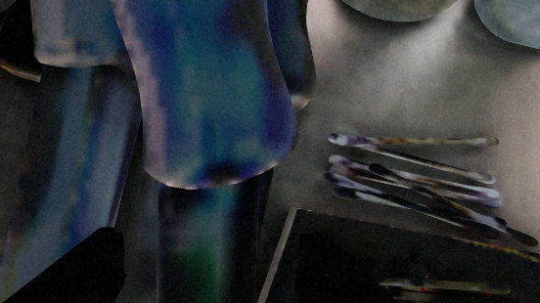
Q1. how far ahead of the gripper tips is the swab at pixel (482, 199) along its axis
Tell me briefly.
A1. Looks like 3.8 centimetres.

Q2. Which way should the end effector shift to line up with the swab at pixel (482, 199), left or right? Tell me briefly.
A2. Hmm, right.

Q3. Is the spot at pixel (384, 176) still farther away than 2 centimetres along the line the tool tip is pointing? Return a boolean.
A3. True

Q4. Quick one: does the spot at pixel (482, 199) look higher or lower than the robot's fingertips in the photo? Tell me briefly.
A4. The spot at pixel (482, 199) is higher in the photo.

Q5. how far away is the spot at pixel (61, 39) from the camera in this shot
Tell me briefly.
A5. 6.4 centimetres, roughly.

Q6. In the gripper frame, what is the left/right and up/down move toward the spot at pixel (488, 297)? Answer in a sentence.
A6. Correction is 9.9 centimetres to the right and 2.9 centimetres down.

